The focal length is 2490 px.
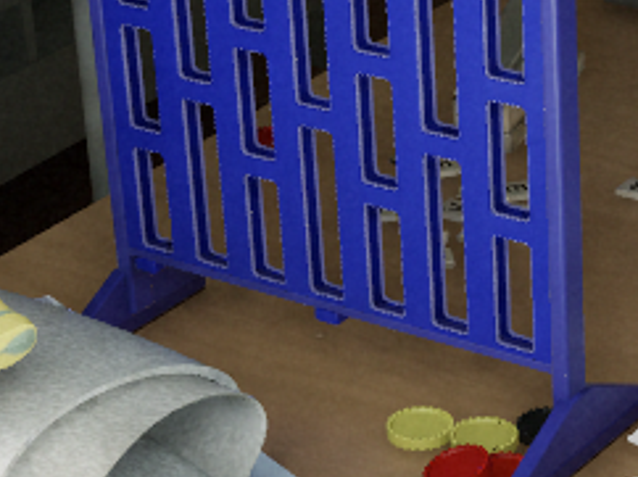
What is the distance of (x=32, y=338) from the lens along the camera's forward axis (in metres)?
1.01

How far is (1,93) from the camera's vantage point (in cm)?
302.7

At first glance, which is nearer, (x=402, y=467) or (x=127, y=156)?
(x=402, y=467)

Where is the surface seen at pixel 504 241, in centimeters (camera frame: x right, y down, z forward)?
(8.1, 0.1, 109.9)

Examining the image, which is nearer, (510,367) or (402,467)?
(402,467)

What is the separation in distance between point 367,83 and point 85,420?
21.1cm

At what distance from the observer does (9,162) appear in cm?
306.4

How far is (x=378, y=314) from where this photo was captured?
1148 millimetres

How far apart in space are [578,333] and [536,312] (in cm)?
2.1

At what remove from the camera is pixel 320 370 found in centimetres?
121.3

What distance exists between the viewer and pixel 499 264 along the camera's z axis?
1.11 meters

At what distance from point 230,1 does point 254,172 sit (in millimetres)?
83

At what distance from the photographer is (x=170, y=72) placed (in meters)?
1.17

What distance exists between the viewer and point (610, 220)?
1.34m

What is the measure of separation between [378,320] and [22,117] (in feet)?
6.46

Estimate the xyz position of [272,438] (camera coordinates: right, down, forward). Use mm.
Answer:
(-21, 93, 1156)
